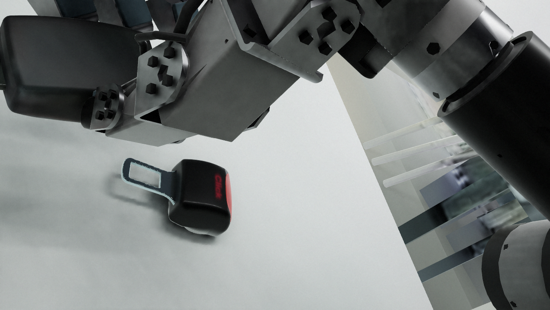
In this picture, how far from the camera is the seat belt buckle extender at pixel [201, 185]? [millimetres] Digits only.
=> 312
In this picture, how far from the camera is the spot at [19, 151]? [millimetres] Digits only.
=> 265
In this picture, how far from the camera is the spot at [114, 157]? [millimetres] Digits only.
=> 311
